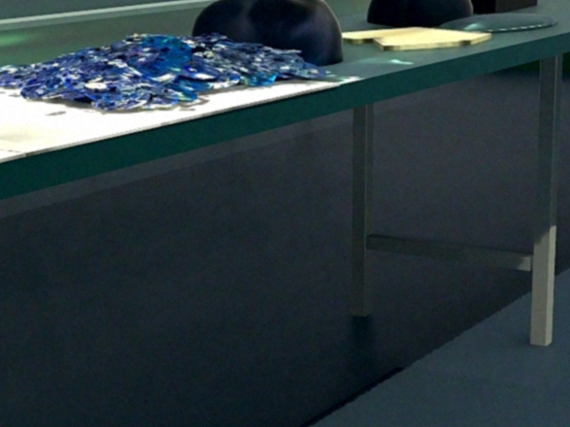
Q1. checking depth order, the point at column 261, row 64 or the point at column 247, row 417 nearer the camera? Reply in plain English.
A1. I'd say the point at column 261, row 64.

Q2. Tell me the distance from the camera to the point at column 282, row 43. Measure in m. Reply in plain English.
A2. 1.60 meters, roughly.

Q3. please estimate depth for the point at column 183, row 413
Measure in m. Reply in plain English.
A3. Roughly 2.69 meters from the viewpoint.

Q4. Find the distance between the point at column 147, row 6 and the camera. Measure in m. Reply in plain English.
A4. I'd estimate 2.47 meters.

